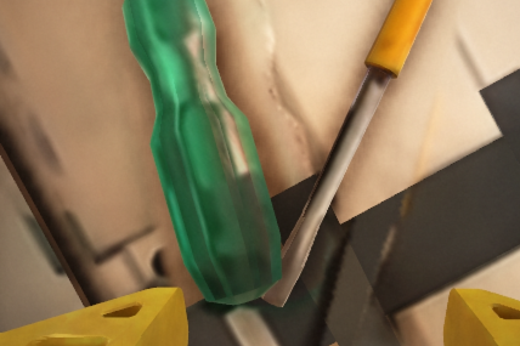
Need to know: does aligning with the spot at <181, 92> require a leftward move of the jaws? yes
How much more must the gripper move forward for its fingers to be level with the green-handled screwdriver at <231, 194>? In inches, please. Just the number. 1.4
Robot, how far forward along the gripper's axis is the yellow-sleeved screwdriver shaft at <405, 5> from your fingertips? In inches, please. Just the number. 3.0
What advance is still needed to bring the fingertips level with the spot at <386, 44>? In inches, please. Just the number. 2.7
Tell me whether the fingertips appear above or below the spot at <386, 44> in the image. below
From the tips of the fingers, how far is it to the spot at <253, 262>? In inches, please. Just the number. 1.3
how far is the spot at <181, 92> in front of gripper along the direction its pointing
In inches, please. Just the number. 2.0
